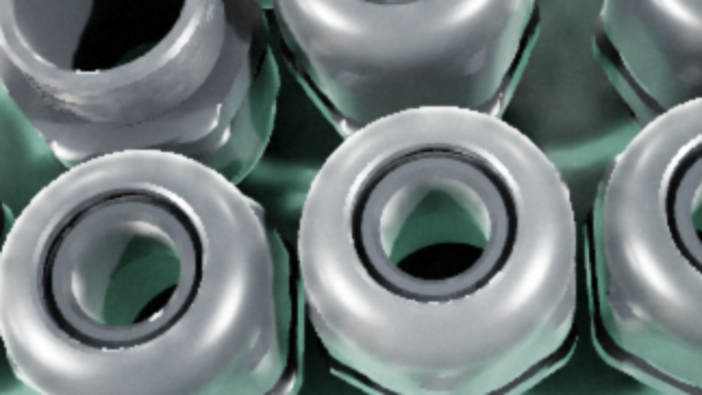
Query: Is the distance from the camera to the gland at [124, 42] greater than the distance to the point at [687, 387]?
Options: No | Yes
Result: Yes
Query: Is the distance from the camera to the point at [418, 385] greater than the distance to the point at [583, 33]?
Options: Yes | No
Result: No
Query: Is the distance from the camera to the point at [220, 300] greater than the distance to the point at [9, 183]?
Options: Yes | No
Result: No
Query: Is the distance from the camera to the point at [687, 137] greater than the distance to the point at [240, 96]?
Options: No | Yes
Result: No
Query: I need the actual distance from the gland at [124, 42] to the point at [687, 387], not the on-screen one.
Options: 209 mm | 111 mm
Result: 111 mm
